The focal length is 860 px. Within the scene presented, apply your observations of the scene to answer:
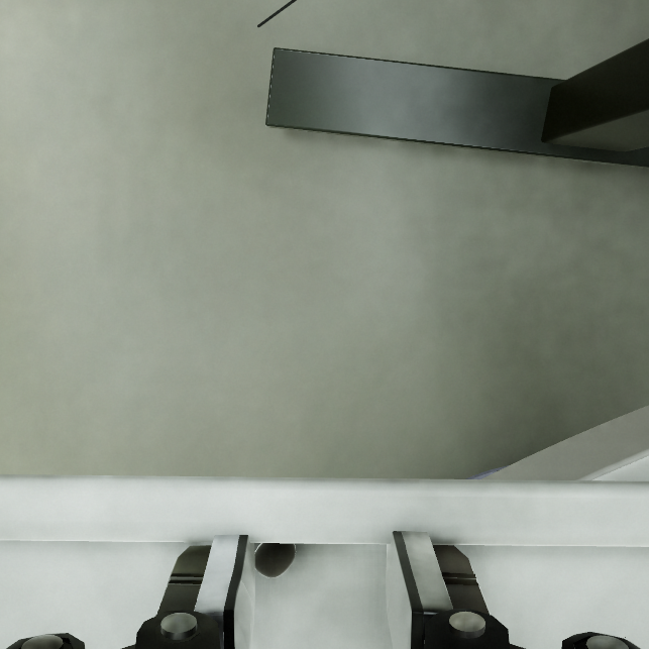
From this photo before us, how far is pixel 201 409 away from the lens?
3.037 ft

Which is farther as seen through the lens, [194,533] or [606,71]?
[606,71]

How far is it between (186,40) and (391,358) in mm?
389

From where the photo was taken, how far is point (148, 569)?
18.5cm

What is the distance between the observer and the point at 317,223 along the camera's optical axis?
0.902m

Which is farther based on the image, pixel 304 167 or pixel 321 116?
pixel 304 167

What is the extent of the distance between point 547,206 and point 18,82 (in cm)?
55.9

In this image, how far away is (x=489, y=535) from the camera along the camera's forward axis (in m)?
0.159

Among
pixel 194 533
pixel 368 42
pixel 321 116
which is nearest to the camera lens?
pixel 194 533

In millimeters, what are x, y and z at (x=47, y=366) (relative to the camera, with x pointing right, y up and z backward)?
(-295, -45, -917)

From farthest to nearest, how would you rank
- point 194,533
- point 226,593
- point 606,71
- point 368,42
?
point 368,42, point 606,71, point 194,533, point 226,593

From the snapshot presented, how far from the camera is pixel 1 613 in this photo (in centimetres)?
18.6

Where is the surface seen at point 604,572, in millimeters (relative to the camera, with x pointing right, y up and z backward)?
(61, -54, -187)

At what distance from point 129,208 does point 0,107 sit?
164 mm

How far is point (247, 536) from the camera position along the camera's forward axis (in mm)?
157

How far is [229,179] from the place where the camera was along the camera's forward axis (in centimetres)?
89.4

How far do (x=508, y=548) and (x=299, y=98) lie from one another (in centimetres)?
68.9

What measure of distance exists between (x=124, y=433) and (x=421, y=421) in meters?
0.321

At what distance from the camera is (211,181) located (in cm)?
89.4

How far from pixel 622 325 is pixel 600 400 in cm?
8.4

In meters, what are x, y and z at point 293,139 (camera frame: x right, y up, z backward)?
(-0.032, 0.190, -0.890)

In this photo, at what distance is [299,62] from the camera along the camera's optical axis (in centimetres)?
81.5

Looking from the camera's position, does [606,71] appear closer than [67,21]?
Yes
